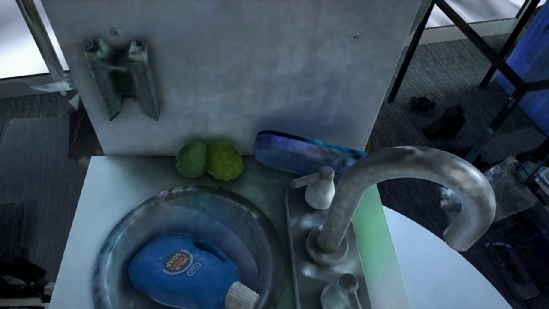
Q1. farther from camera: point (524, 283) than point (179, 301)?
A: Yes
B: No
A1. A

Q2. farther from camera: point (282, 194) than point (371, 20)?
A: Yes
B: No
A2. A

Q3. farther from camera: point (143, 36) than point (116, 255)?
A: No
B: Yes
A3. A

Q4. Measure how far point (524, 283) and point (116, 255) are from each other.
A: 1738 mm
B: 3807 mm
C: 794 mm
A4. A

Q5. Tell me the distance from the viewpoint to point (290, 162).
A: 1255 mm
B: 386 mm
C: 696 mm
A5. B

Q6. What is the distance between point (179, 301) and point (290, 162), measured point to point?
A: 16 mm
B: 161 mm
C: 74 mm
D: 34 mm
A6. B

